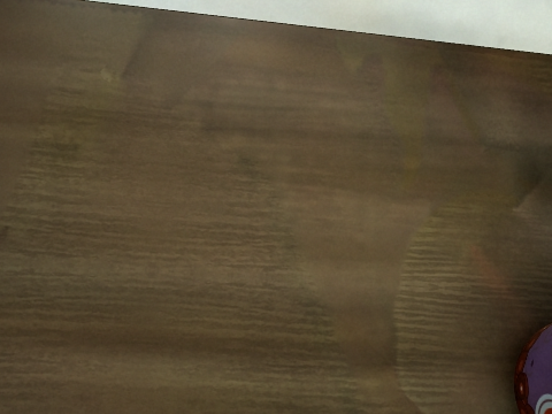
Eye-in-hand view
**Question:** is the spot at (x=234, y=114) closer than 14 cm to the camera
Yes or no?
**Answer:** No

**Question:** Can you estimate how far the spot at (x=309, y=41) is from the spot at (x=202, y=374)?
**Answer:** ~16.3 cm

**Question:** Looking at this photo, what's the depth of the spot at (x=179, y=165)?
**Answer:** ~30.1 cm

